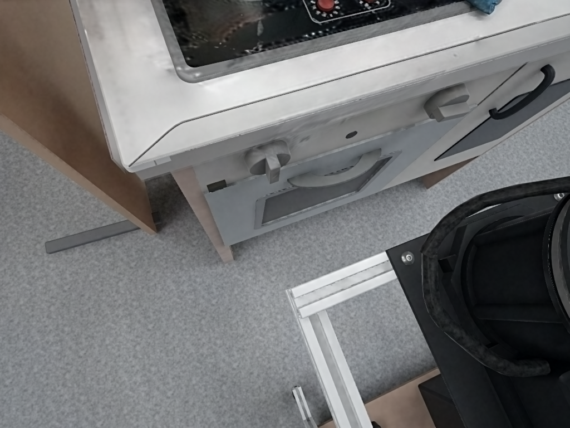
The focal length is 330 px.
Operator: Could you figure out which of the oven knob at (274, 152) and the toy oven door at (317, 193) is farther away?
Robot: The toy oven door.
Operator: Does the surface at (72, 111) lie farther from the camera than the surface at (43, 293)? Reply YES or NO.
Robot: NO.
Operator: From where this photo was taken, how far away is the surface at (30, 175), in centimetres?
Robot: 87.6 cm.
Operator: Is the distance from the camera to the surface at (213, 219) smaller than the distance from the camera to the surface at (56, 244)? Reply YES or NO.
Robot: YES.
Operator: Pick the farther one: the surface at (131, 374) or the surface at (60, 104).
Robot: The surface at (131, 374).
Operator: Find the distance between the oven knob at (274, 152) and the toy oven door at (317, 193). (in centimetres)
Robot: 24.6 cm.
